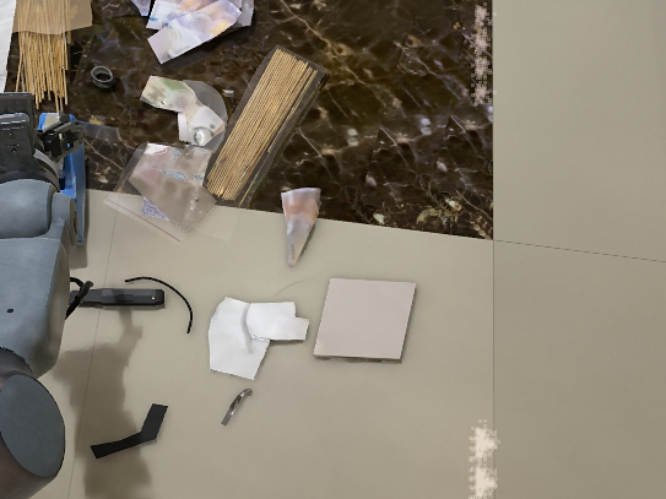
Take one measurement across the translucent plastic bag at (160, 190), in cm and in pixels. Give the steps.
Real span ≈ 15.0 cm
Opposite edges: (142, 224), (186, 144)
Span in the image = √((186 − 142)² + (224 − 144)²) = 91 px
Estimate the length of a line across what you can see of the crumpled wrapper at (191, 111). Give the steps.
Real span ≈ 14.2 cm
Opposite edges: (144, 88), (225, 128)
Span in the image = √((225 − 144)² + (128 − 88)²) = 90 px
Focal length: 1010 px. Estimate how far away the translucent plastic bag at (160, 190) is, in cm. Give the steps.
Distance from the camera = focal length × real span ÷ span in the image = 1010 × 15.0 ÷ 91 = 166.5 cm
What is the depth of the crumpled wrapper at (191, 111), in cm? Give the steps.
Distance from the camera = focal length × real span ÷ span in the image = 1010 × 14.2 ÷ 90 = 159.4 cm
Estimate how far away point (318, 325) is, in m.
1.560
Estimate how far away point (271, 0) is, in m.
1.779
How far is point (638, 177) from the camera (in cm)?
183.3
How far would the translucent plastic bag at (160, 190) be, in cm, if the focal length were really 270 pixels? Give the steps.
Distance from the camera = focal length × real span ÷ span in the image = 270 × 15.0 ÷ 91 = 44.5 cm
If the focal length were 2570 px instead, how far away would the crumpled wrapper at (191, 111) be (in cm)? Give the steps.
Distance from the camera = focal length × real span ÷ span in the image = 2570 × 14.2 ÷ 90 = 405.5 cm
